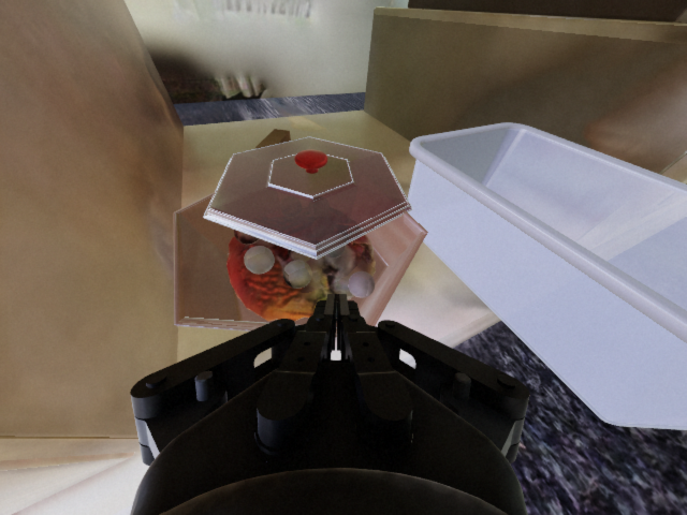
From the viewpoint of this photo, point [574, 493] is 202 millimetres away.
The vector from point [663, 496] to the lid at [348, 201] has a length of 420 millimetres.
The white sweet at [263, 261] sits 188 millimetres from the camera.
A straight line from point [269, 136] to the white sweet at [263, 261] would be 380 millimetres long.
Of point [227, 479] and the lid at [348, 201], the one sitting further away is the lid at [348, 201].
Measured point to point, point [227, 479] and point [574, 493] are 342 millimetres apart.
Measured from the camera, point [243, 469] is 45 millimetres away.
